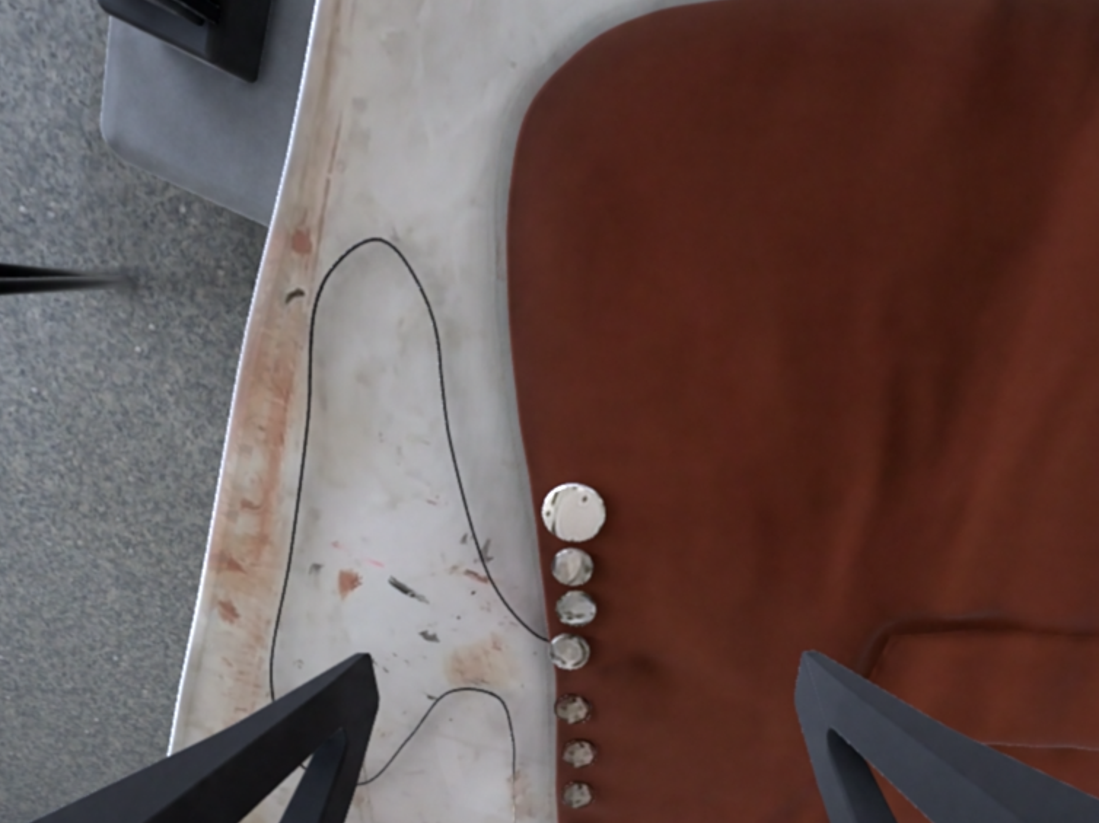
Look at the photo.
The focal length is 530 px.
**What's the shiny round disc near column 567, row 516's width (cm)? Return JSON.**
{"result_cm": 1.9}

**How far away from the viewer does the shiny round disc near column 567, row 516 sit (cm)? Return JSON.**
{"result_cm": 16.3}

